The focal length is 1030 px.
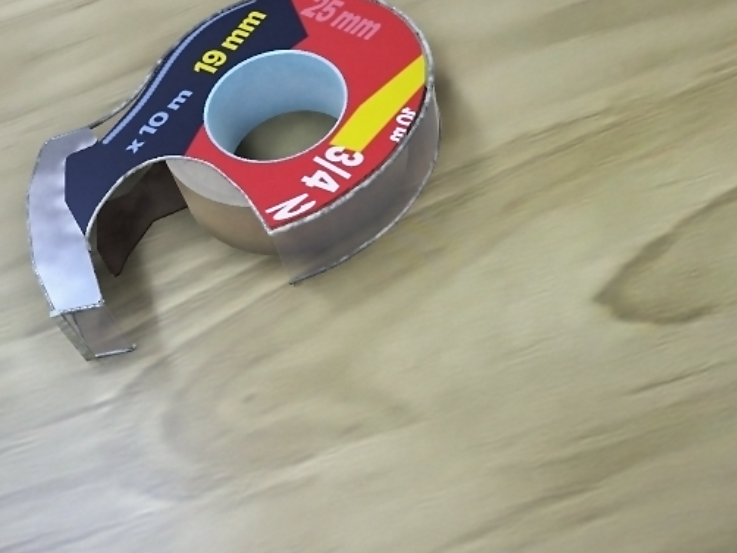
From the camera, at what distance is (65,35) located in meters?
0.25

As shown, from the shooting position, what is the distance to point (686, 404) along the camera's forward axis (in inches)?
7.05

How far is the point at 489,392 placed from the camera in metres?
0.19

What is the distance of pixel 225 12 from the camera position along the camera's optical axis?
221 millimetres

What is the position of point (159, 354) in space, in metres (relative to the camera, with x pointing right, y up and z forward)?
(-0.041, -0.015, 0.200)

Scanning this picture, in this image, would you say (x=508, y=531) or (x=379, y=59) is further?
(x=379, y=59)

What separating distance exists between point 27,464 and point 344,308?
0.218 feet

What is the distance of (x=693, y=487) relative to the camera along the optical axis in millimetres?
172

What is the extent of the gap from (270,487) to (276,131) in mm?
82

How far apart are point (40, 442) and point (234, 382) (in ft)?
0.13

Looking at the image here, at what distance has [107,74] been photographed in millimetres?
243

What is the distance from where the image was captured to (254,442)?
0.613 feet

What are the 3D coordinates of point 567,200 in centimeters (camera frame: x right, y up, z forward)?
(3.9, 1.5, 20.5)

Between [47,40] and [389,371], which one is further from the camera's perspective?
[47,40]

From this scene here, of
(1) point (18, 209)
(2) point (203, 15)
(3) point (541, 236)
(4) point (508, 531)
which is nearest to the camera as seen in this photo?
(4) point (508, 531)

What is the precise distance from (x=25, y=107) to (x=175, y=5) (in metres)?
0.04

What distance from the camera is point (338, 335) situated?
19.6cm

